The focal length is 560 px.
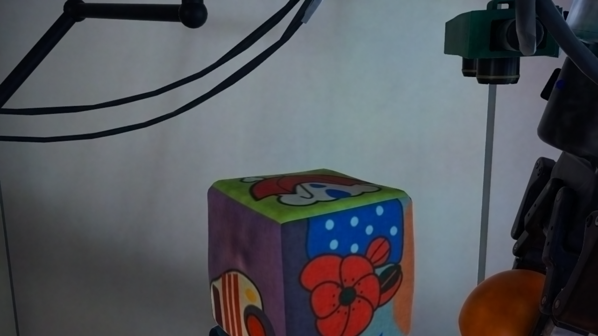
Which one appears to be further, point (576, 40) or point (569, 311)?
point (569, 311)

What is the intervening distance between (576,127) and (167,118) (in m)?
0.283

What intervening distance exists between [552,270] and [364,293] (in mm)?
108

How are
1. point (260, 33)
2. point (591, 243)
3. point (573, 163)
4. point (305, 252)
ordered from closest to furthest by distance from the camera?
point (305, 252)
point (591, 243)
point (573, 163)
point (260, 33)

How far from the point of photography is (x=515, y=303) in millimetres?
315

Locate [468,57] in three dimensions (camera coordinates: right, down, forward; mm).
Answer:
(73, -48, 240)

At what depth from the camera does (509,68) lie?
271mm

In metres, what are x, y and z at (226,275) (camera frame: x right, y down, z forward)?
(-0.035, 0.052, 0.273)

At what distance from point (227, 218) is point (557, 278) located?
17.3cm

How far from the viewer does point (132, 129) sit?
0.433 meters

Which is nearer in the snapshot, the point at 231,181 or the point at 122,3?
the point at 231,181

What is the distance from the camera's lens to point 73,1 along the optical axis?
0.892m

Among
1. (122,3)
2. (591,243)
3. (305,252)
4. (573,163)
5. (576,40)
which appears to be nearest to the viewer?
(576,40)

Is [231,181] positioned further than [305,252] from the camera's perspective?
Yes

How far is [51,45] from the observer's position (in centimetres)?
89.3

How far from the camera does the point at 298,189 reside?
267mm

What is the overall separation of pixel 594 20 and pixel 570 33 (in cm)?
14.2

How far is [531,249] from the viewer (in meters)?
0.364

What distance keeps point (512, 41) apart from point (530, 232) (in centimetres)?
17.4

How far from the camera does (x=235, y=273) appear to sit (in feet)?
0.866

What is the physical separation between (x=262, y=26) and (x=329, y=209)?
22.1 centimetres

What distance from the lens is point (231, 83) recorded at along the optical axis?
1.375 ft

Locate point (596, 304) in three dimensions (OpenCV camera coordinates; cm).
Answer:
(13.9, 6.4, 26.1)
